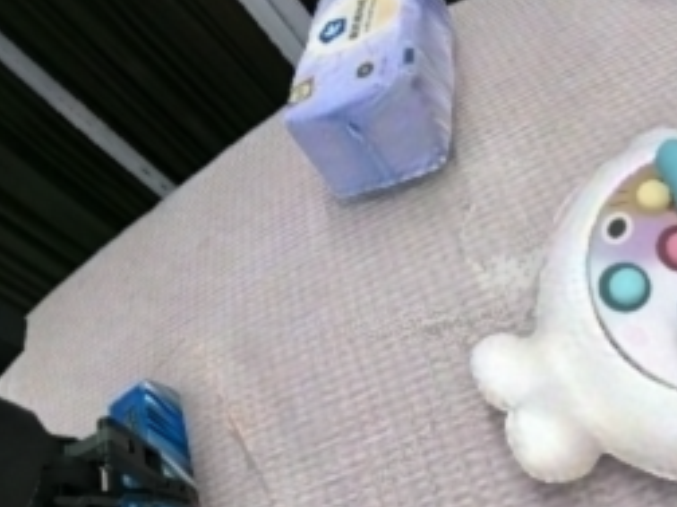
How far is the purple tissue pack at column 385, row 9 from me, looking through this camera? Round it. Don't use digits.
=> thirty-nine centimetres
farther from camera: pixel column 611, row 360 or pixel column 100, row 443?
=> pixel column 100, row 443
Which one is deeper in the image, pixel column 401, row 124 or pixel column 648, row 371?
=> pixel column 401, row 124
